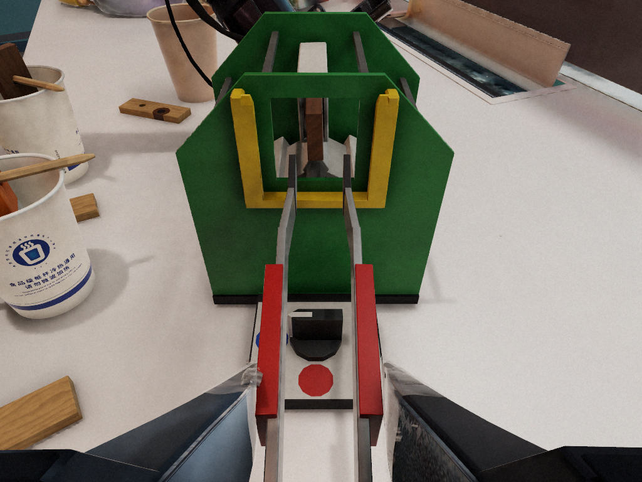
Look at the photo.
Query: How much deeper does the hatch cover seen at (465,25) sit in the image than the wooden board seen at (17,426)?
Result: 17.8 inches
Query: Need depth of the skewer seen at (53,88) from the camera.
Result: 12.6 inches
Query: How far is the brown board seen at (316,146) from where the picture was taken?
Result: 8.2 inches
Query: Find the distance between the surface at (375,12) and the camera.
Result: 11.8 inches
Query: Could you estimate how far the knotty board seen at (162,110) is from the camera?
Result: 18.7 inches
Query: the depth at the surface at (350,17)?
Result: 9.7 inches
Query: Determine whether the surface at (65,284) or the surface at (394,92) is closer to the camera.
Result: the surface at (394,92)
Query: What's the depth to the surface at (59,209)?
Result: 9.5 inches
